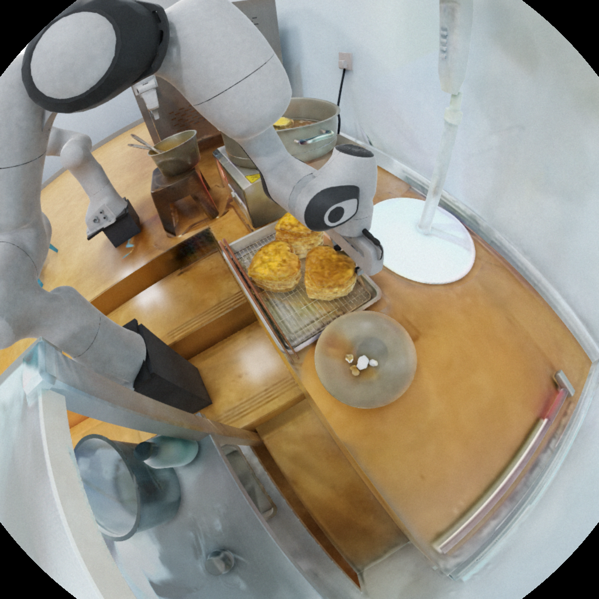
Looking at the small plate at pixel column 366, row 353 and the steel batter bowl at pixel column 178, row 159, the camera sits closer to the small plate.
The camera is separated from the point at column 137, row 237 by 926 millimeters.
Measured from the camera, the brown wooden chopsticks at pixel column 256, row 303 sit behind the point at column 340, row 149 by 248 millimeters.
The depth of the white pedestal fan at pixel column 410, row 247 is 701 millimeters.
Of the heart cake at pixel column 318, row 264 and the point at column 188, row 496, the camera is farther from the heart cake at pixel column 318, row 264.
Measured point to point, the point at column 340, row 149 and the steel batter bowl at pixel column 178, row 159 are 620 millimeters apart.
The depth gap between the point at column 44, row 399 and the farther point at column 270, row 200 is 641 millimeters.
The 3D distance between the white pedestal fan at pixel column 410, row 247 and the heart cake at pixel column 318, row 264 comes to 303 millimeters.
